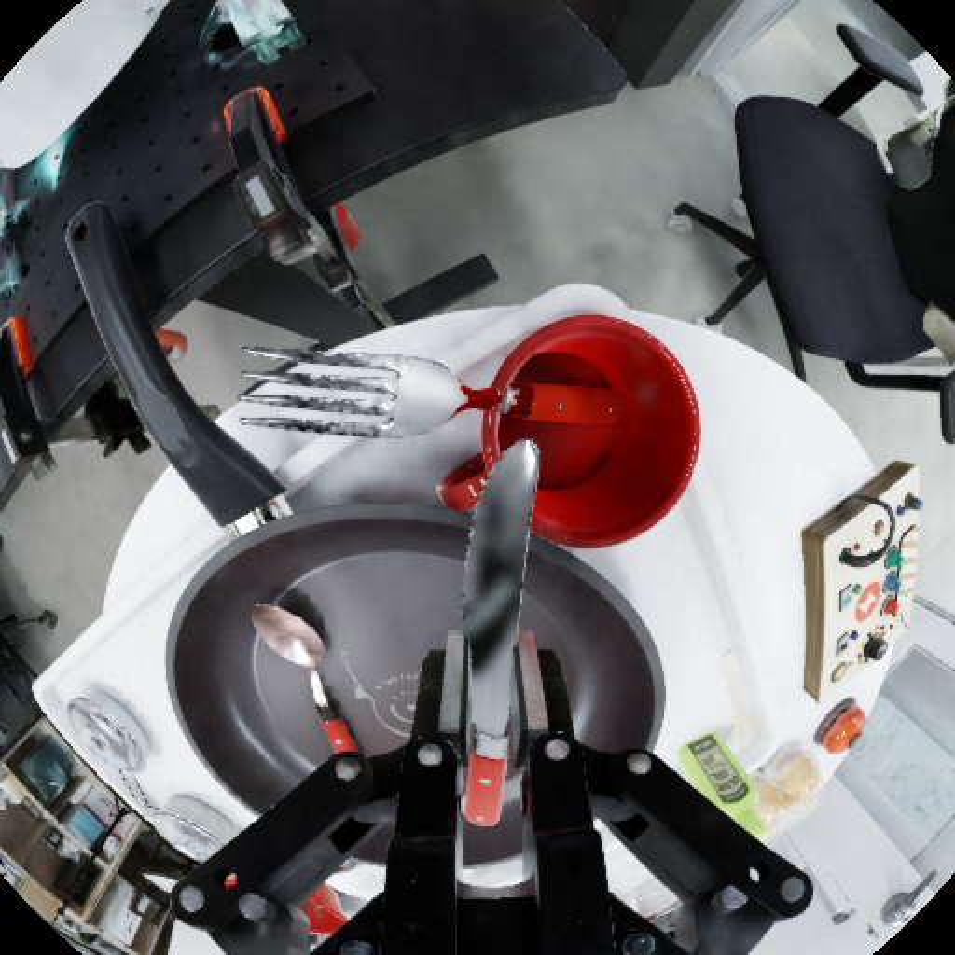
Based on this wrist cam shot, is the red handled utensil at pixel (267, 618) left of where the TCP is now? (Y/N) Y
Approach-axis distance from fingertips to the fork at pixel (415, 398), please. 3 centimetres
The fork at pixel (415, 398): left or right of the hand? left
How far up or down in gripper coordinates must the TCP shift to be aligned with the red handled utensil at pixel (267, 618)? down 7 centimetres
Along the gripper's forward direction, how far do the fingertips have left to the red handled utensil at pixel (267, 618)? 8 centimetres
